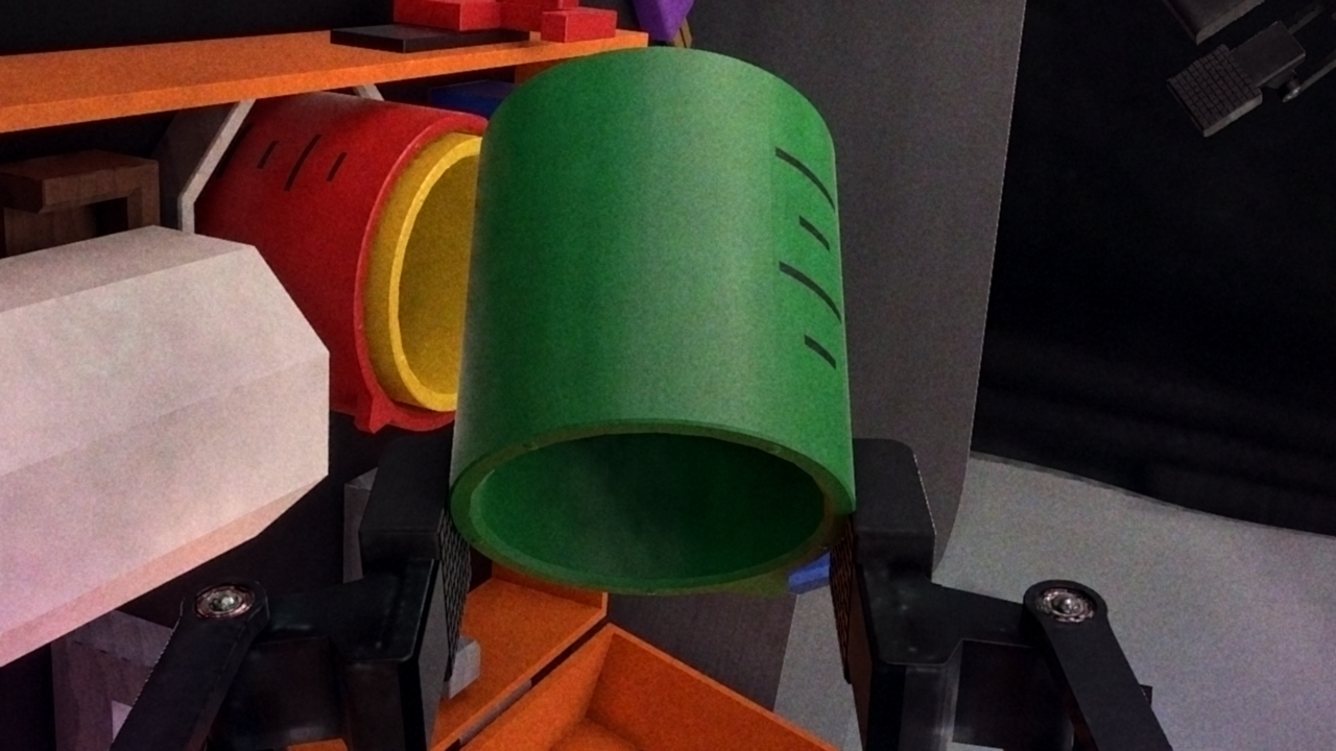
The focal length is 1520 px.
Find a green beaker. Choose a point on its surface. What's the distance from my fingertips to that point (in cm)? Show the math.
Where the fingertips would meet: pixel (648, 527), depth ≈ 16.1 cm
Green beaker: pixel (659, 256), depth ≈ 14.1 cm
Forward = object depth - fingertip depth = 14.1 - 16.1 = -2.0 cm
Right of the fingertips ≈ 0.1 cm
Down from the fingertips ≈ -2.7 cm
Distance = √(forward² + right² + down²) = √((-2.0)² + 0.1² + (-2.7)²) = 3.4 cm
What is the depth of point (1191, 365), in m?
1.04
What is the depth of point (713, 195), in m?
0.15
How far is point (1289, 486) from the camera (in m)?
1.01
